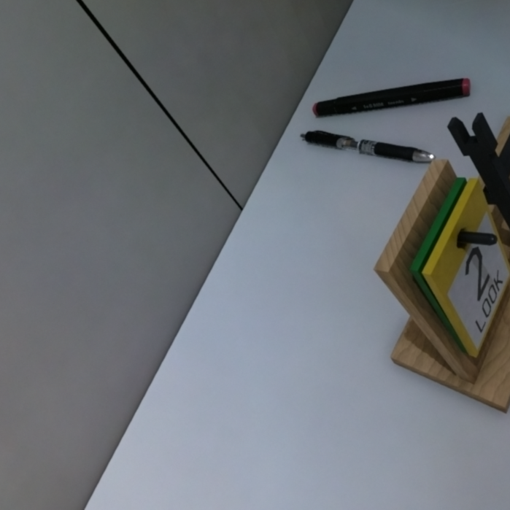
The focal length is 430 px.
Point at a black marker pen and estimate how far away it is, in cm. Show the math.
Pixel: (355, 100)
Edges: (334, 107), (423, 92)
Size in pixels = sqrt((423 - 334)^2 + (107 - 92)^2) = 90 px
Real size ≈ 9.0 cm
Depth = focal length * real size / size in pixels = 430 * 9.0 / 90 = 43.0 cm
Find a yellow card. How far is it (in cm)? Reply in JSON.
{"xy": [470, 271], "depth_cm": 20.1}
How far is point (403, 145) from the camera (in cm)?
39.0
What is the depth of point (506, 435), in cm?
22.8
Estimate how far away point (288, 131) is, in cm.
48.7
